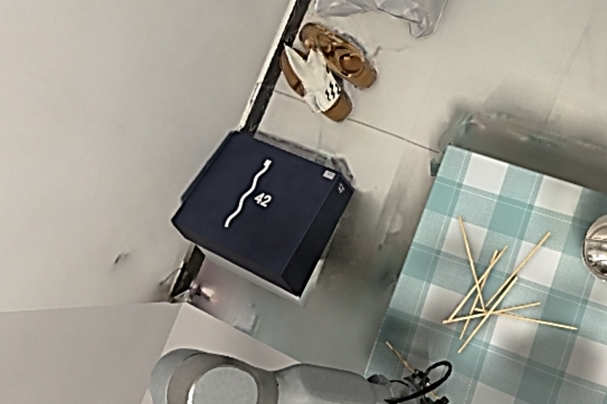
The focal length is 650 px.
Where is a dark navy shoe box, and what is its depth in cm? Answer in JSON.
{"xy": [272, 214], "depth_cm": 175.8}
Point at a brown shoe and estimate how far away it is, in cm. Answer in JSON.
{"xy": [353, 60], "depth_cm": 194.2}
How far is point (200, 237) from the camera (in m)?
1.781
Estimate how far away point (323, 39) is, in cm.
191.7
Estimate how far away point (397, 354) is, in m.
1.366
